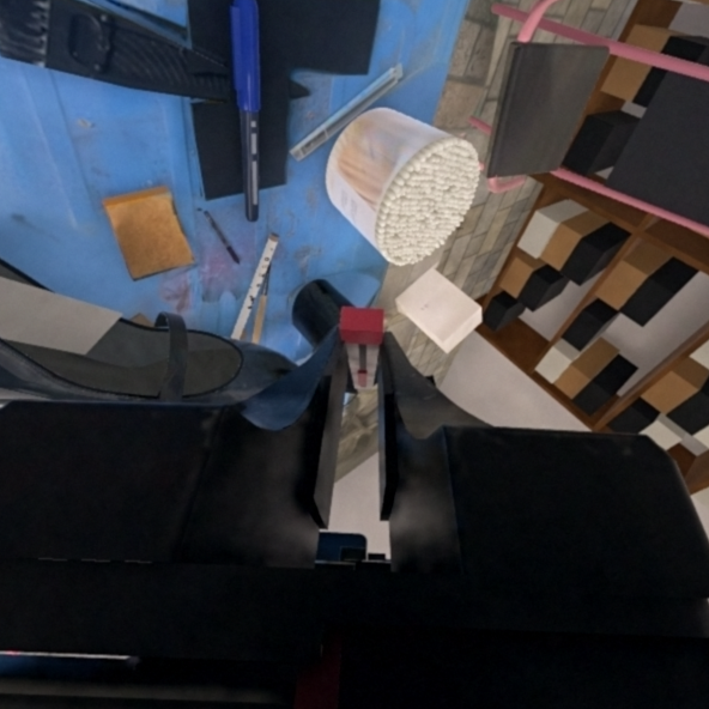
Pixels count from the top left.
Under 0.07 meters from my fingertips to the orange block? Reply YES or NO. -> NO
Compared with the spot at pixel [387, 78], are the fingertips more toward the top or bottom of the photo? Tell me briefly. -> The fingertips are nearer the bottom of the photo than the spot at pixel [387, 78].
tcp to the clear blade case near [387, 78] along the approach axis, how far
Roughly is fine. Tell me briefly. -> 0.22 meters more.
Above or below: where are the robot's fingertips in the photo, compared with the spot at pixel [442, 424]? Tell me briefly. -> The robot's fingertips appear above the spot at pixel [442, 424] in the photo.
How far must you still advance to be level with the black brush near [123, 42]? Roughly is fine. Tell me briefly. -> Estimated 0.11 meters.
